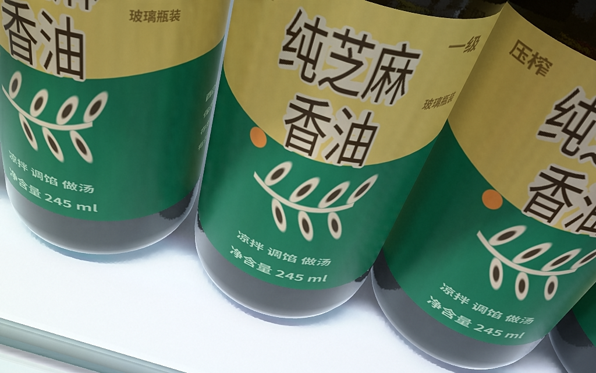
### Which is the far one, the bottle at [293, 153] or the surface at [517, 366]?
The surface at [517, 366]

### Which is more close to camera, the surface at [204, 191] or the surface at [42, 66]?
The surface at [42, 66]

### How far is the surface at [483, 249] from where the picture was taken?
Approximately 139 mm

### Say whether the surface at [320, 286] sits closer to the lens than the surface at [96, 43] does.
Nope

### For this image, determine the depth of the surface at [376, 293].
Approximately 178 mm

